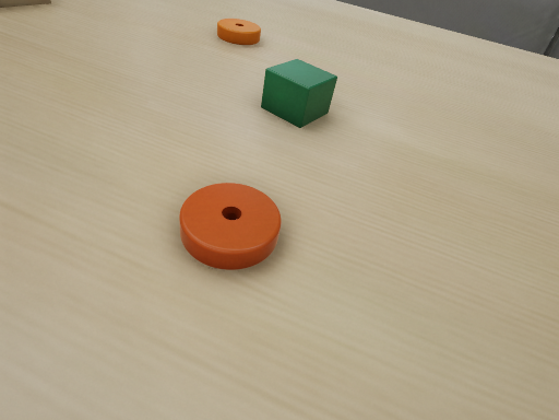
[INFO] the orange ring at [236, 235] depth (from camera): 12.0cm.
[INFO] Distance (point [378, 88], the orange ring at [236, 235]): 20.2cm.
[INFO] Euclidean point [437, 326]–point [102, 399]: 10.2cm.
[INFO] distance camera to point [301, 202]: 15.4cm.
[INFO] point [378, 88] observed depth: 26.8cm.
[INFO] point [95, 197] distance from viewpoint: 13.7cm.
[INFO] point [437, 326] depth value: 11.8cm.
[INFO] point [346, 380] distance from lens: 10.0cm.
